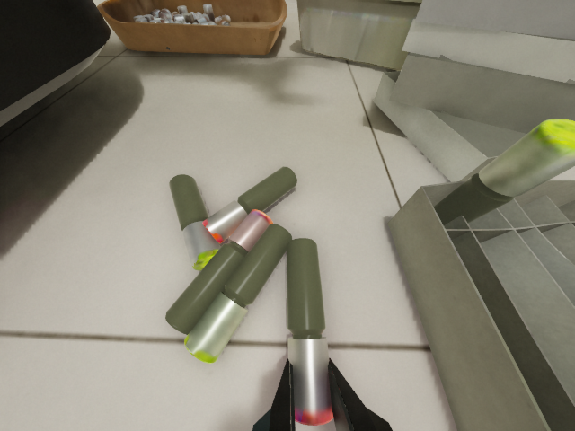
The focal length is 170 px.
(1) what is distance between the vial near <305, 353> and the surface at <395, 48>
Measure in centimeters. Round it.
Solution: About 38 cm.
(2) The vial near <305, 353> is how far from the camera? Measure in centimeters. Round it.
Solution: About 8 cm.
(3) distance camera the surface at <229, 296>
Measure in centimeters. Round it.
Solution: About 9 cm.
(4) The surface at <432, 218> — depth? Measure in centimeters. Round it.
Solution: About 9 cm.
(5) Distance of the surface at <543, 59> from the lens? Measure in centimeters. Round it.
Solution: About 11 cm.
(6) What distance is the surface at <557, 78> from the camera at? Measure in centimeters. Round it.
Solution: About 11 cm.
